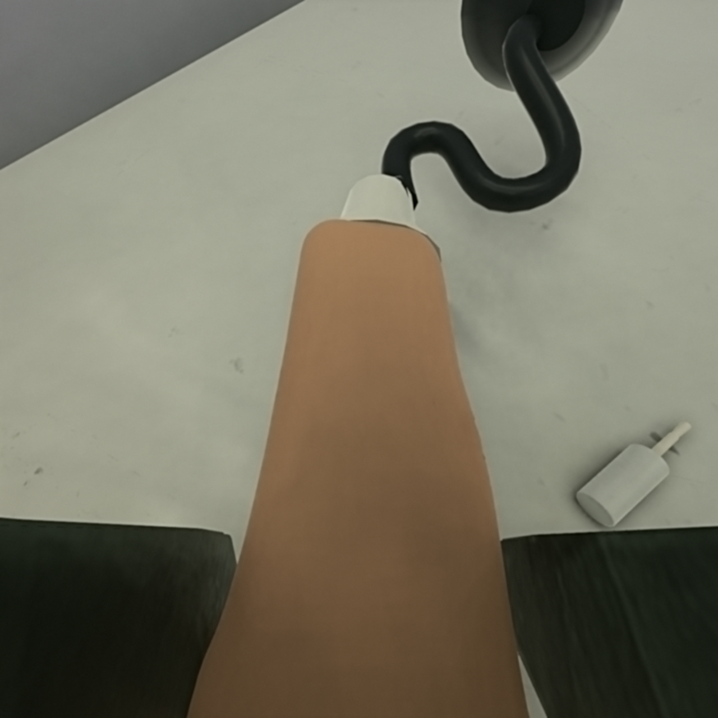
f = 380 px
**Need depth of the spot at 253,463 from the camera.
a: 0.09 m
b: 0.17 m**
b: 0.17 m

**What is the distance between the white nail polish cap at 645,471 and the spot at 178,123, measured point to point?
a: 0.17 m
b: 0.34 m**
b: 0.34 m

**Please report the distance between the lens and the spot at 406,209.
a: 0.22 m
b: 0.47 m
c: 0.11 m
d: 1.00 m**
c: 0.11 m

